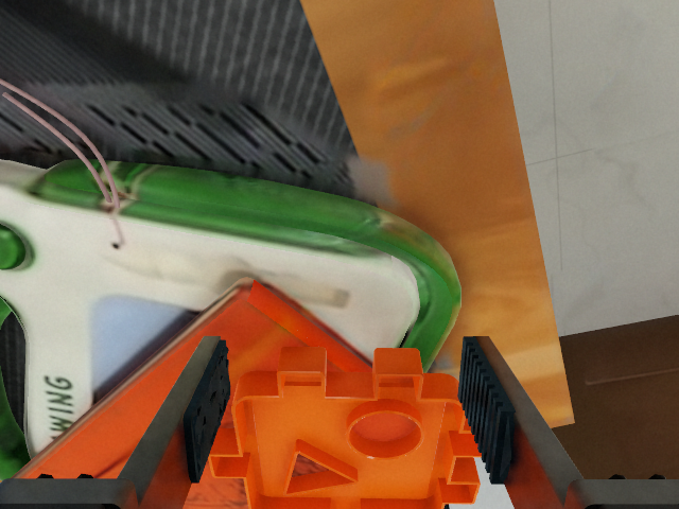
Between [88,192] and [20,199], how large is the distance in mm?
22

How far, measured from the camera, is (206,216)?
18.3 cm

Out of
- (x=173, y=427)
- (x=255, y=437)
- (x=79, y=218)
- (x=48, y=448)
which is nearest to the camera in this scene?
(x=173, y=427)

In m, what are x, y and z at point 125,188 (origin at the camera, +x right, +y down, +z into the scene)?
(-0.080, -0.025, 0.181)

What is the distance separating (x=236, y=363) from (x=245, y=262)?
0.144ft

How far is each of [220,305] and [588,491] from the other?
0.133 metres

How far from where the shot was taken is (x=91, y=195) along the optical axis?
0.588ft

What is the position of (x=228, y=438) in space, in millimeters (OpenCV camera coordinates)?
(-49, 82, 214)

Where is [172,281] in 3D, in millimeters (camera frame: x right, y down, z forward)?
(-66, 11, 189)

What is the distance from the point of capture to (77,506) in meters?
0.088

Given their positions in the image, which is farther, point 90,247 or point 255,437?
point 255,437

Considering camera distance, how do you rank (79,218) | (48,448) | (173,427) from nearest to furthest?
(173,427)
(79,218)
(48,448)

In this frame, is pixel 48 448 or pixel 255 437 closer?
pixel 255 437

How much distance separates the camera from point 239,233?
0.585 feet

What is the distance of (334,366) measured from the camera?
7.75 inches

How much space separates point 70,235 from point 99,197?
0.058 ft

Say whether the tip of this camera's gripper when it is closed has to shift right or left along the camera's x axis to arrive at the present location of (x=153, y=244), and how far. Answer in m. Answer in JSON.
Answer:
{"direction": "left", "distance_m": 0.072}

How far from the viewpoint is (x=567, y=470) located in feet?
0.347

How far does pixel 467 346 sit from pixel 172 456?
0.095 m

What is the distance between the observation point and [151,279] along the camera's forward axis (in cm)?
18.9

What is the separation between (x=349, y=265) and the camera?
0.599 feet

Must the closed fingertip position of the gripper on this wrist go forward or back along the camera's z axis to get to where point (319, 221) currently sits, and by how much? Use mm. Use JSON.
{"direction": "forward", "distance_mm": 20}

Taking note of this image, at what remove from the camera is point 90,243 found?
0.181 metres

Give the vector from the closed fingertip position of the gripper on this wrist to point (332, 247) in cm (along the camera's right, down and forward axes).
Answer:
(-0.5, -4.2, 1.6)

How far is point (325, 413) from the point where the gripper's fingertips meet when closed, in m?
0.052

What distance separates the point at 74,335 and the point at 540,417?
0.611ft
